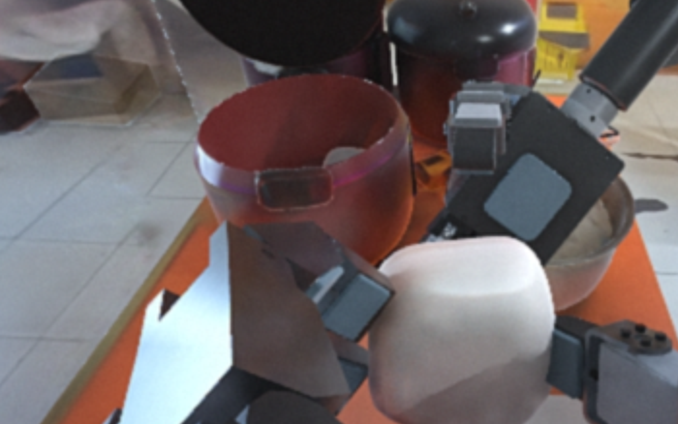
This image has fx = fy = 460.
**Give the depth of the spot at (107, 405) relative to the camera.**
Its depth is about 59.6 centimetres.

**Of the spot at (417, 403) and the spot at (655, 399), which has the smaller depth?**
Pretty sure it's the spot at (655, 399).

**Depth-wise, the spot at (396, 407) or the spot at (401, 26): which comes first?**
The spot at (396, 407) is closer to the camera.

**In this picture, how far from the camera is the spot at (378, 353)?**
17.6 centimetres.

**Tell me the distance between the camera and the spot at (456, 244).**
Maybe 19.0 centimetres.

